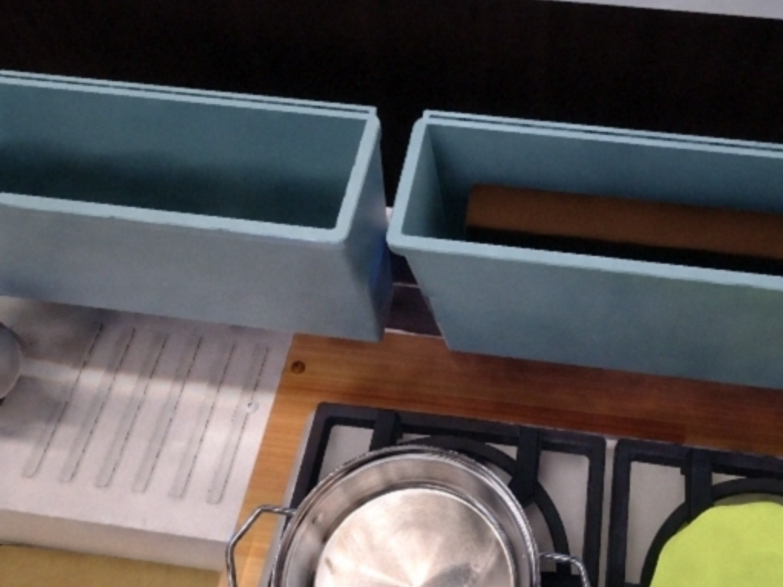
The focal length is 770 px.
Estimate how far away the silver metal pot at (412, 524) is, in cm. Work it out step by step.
True size ≈ 11.6 cm
Edges: (229, 541), (535, 541)
Size in pixels = 535 - 229 = 306 px
Depth = focal length * true size / size in pixels = 770 * 11.6 / 306 = 29.2 cm
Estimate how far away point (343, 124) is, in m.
0.266
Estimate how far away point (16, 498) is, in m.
0.361
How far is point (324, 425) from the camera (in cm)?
35.6
